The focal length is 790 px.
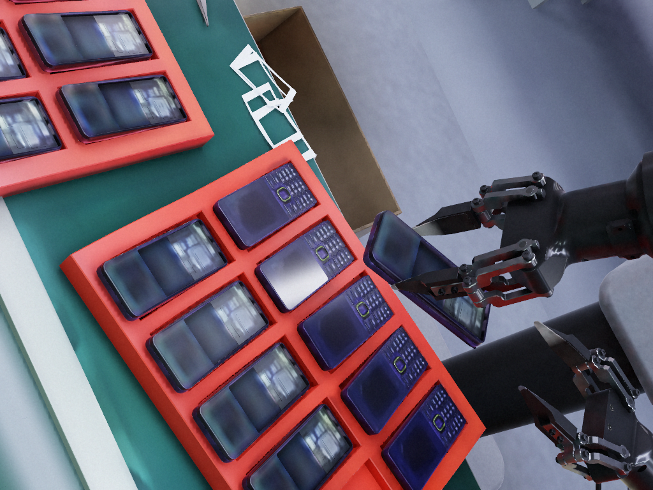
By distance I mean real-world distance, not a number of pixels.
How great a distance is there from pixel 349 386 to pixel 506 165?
1.84m

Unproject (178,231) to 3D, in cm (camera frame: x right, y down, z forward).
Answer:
(-13.4, -1.2, 71.1)

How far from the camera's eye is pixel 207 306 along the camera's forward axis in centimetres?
69.6

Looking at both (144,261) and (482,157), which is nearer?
(144,261)

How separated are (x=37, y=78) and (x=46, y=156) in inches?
3.00

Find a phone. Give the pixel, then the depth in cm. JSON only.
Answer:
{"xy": [393, 251], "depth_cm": 59.8}

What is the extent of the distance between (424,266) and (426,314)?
0.98 meters

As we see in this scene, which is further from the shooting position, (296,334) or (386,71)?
(386,71)

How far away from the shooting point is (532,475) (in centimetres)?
198.8

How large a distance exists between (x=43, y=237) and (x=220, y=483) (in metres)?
0.25

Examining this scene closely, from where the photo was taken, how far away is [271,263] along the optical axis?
0.75 m

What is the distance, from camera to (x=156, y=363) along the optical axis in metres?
0.64

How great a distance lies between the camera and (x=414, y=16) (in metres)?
2.47

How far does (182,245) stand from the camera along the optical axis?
0.71 metres

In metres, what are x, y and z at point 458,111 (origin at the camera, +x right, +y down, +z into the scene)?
(0.405, -0.410, 2.417)

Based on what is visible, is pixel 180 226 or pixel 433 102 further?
pixel 433 102

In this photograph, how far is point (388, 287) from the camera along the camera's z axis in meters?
0.85

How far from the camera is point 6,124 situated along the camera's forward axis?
646 millimetres
